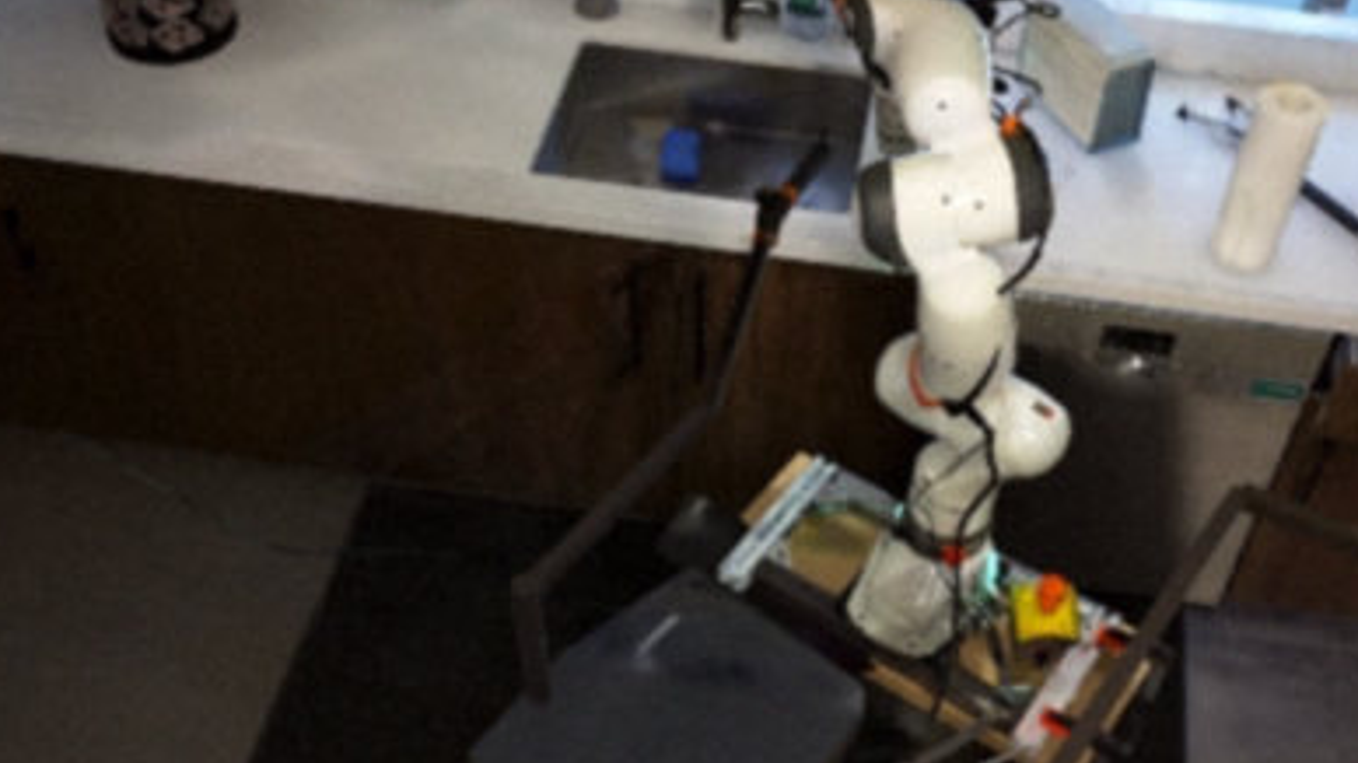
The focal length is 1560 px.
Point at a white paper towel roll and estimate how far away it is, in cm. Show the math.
Location: (1275, 173)
Edges: (1234, 269), (1300, 84)
Apparent size = √((1300 - 1234)² + (269 - 84)²) = 196 px
True size ≈ 29.6 cm
Distance from the camera = focal length · true size / apparent size = 1560 · 29.6 / 196 = 235.6 cm
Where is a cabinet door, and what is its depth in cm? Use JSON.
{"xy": [561, 316], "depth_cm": 271.7}
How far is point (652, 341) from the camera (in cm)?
273.0
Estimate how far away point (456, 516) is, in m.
3.20
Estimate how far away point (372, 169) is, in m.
2.54
